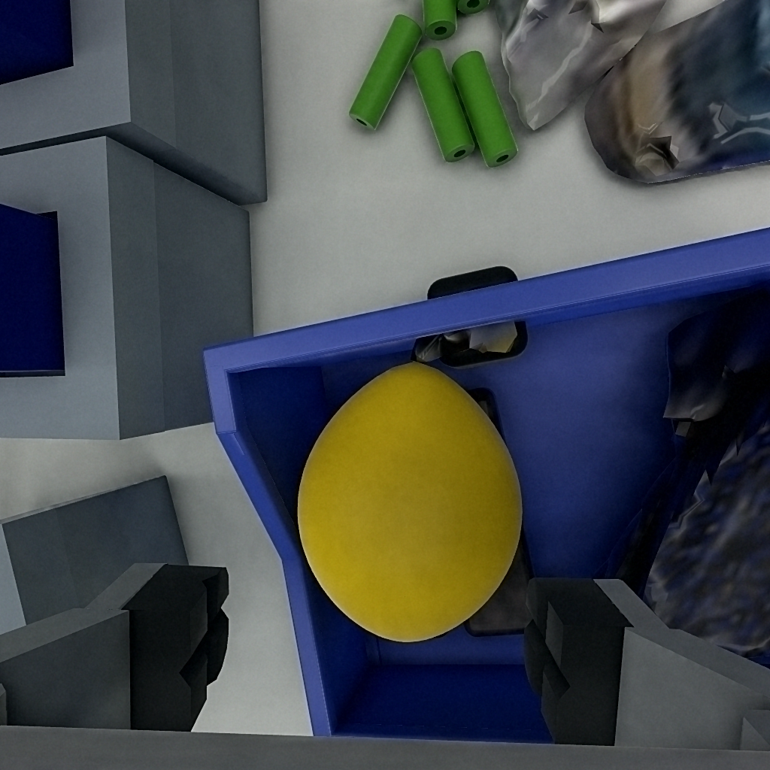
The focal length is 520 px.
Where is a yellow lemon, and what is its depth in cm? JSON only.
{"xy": [450, 520], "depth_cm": 13.1}
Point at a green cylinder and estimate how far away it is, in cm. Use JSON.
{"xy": [448, 114], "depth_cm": 19.4}
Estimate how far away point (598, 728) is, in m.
0.072
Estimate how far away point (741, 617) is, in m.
0.154
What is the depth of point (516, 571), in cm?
18.8
